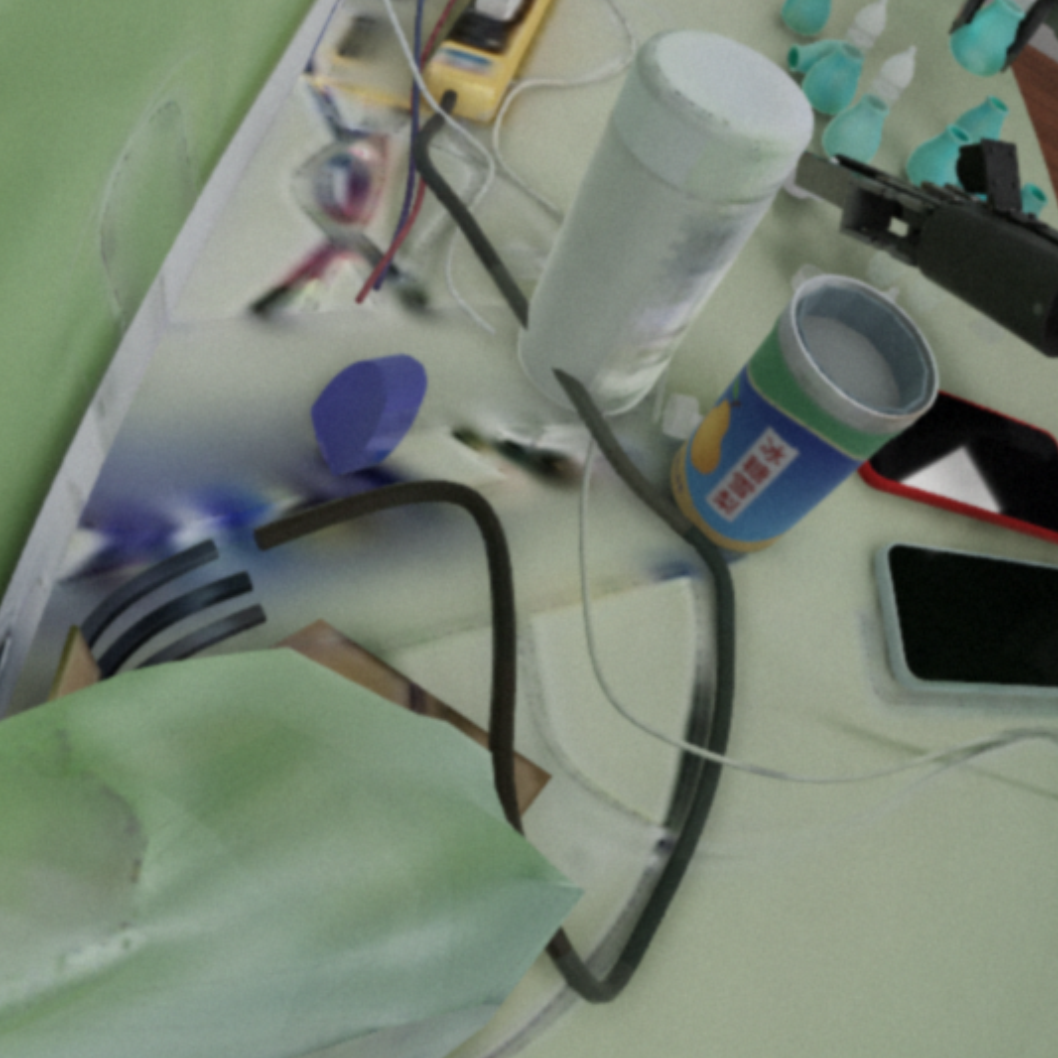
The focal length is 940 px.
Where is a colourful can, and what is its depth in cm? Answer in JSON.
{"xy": [743, 467], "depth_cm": 35.7}
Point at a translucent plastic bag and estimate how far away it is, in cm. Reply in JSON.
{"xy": [302, 878], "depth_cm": 13.2}
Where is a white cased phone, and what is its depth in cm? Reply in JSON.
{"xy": [979, 612], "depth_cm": 41.6}
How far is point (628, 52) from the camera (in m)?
0.533
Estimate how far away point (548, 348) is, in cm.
38.8
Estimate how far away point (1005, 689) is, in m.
0.405
